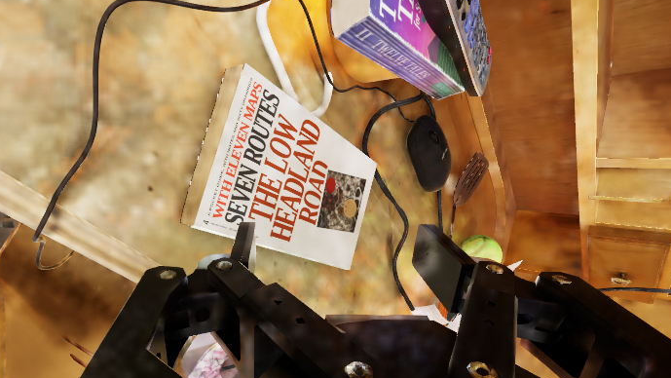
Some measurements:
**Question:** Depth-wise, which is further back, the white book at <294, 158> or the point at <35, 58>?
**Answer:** white book at <294, 158>

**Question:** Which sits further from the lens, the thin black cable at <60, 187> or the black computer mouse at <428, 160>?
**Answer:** black computer mouse

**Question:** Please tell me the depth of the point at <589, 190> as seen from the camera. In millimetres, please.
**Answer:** 543

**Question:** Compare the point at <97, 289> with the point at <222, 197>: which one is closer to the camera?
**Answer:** point at <222, 197>

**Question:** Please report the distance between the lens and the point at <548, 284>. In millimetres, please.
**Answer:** 123

